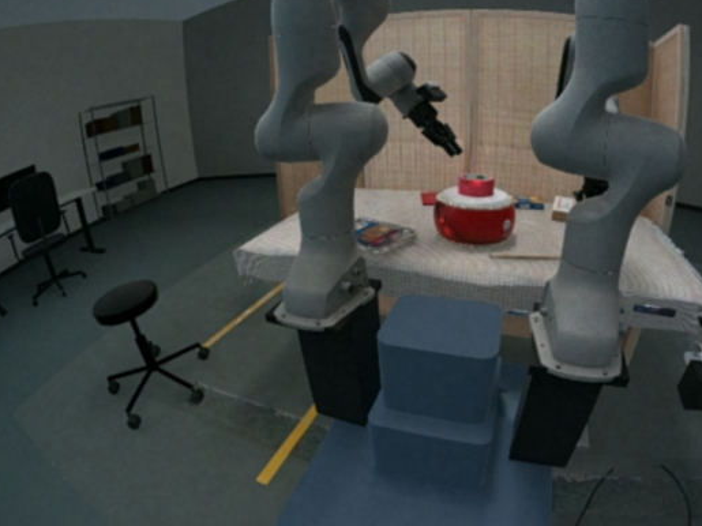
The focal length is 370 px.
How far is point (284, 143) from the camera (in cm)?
59.8
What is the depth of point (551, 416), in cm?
66.9
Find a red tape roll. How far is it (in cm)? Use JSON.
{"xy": [470, 187], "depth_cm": 97.3}
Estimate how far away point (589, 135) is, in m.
0.448
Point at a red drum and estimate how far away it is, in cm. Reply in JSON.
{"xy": [495, 217], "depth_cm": 94.8}
